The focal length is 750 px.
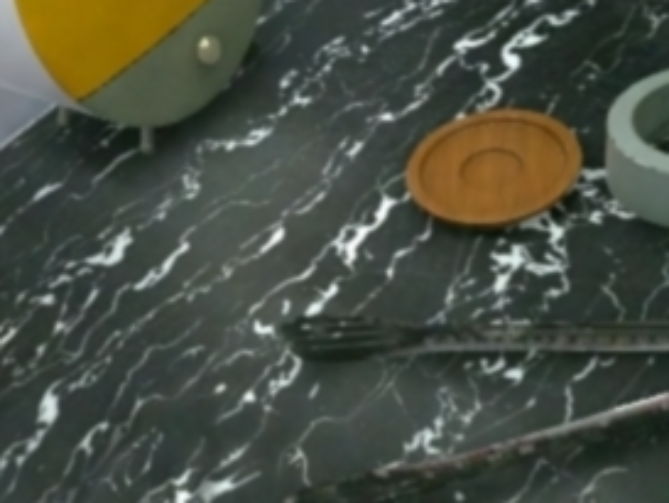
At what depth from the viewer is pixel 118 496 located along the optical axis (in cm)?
40.8

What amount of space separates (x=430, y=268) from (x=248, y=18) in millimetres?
301

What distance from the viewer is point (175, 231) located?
0.556 metres

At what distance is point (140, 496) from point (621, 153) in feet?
1.093

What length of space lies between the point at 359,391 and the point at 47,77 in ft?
1.043

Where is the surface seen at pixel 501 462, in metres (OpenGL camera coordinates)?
(0.076, -0.099, -0.352)

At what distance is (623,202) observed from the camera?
0.464 m

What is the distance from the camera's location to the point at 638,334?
0.394 metres

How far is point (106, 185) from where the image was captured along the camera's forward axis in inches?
24.40

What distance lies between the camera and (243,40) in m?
0.646

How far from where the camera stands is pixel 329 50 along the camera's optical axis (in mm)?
673

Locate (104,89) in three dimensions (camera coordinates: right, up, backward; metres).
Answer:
(-0.172, 0.119, -0.546)

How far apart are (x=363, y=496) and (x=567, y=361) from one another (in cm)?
13.5

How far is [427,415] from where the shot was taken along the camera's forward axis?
40.0cm
